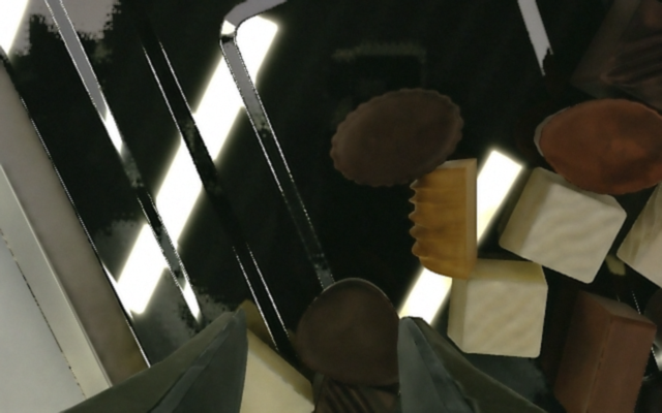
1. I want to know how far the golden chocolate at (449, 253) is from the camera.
about 16.6 cm
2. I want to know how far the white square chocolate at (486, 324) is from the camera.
about 17.5 cm
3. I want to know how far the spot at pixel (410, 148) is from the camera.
about 16.5 cm
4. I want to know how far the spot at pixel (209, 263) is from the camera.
about 19.4 cm
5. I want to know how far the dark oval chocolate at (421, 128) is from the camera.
about 16.4 cm
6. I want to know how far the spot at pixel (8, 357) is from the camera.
about 20.8 cm
